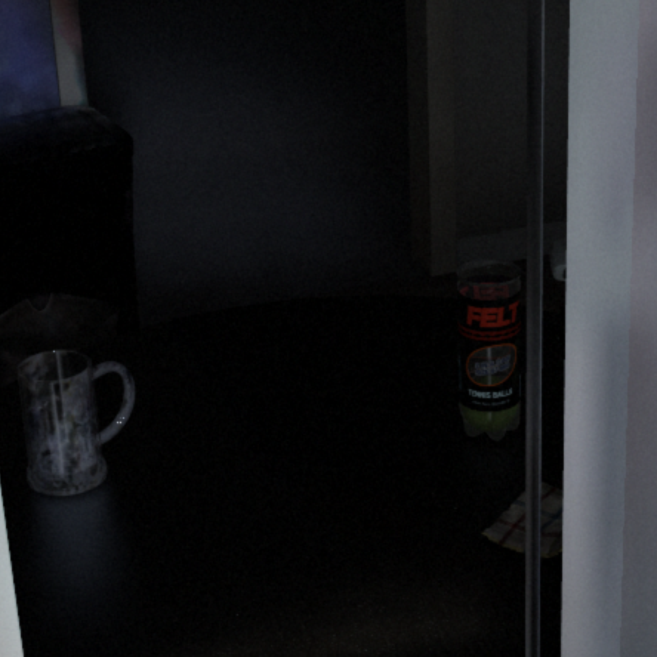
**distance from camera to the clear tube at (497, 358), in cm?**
Its depth is about 220 centimeters.

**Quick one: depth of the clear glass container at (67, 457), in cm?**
Depth: 216 centimeters.

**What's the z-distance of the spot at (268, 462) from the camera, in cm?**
Around 223 centimeters.

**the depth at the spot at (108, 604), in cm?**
196 centimeters or so.

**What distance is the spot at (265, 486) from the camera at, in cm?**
It's about 218 centimeters away.

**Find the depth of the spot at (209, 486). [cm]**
The spot at (209, 486) sits about 219 centimeters away.

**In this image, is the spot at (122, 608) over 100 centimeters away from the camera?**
yep

